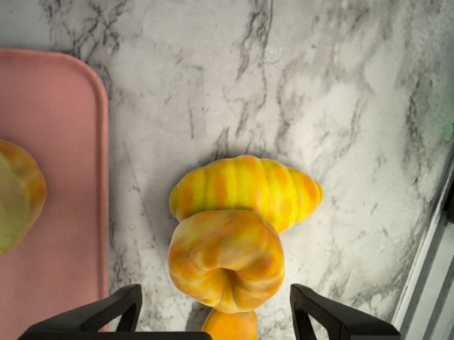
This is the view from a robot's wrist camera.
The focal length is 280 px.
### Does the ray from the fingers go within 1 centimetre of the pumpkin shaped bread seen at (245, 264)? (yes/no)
no

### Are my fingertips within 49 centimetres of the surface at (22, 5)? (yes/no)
yes

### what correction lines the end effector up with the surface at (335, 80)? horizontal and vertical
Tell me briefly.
Just 10.3 centimetres right and 14.0 centimetres up.

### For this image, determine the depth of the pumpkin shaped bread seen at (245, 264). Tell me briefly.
The pumpkin shaped bread seen at (245, 264) sits about 19.7 centimetres away.

